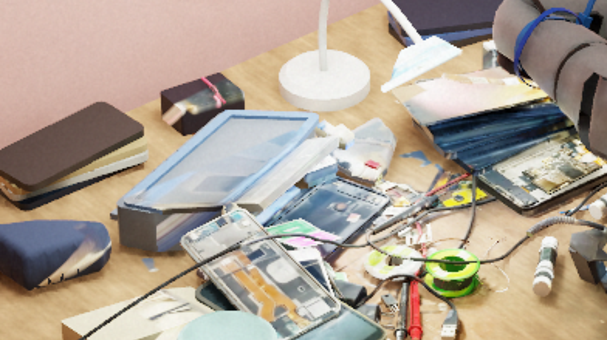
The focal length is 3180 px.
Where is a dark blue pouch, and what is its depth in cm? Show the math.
Position in the image: (36, 241)
Edges: (55, 219), (55, 283)
Size in the image = 283 − 219 = 64 px
Physical size ≈ 5.9 cm
Depth = focal length × physical size ÷ size in the image = 3180 × 5.9 ÷ 64 = 293.2 cm
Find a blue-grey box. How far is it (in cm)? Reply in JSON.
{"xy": [231, 170], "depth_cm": 293.8}
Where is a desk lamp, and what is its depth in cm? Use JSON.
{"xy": [312, 74], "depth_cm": 313.2}
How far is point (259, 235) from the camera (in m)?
2.85
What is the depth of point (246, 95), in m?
3.14
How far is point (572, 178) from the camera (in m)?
3.00
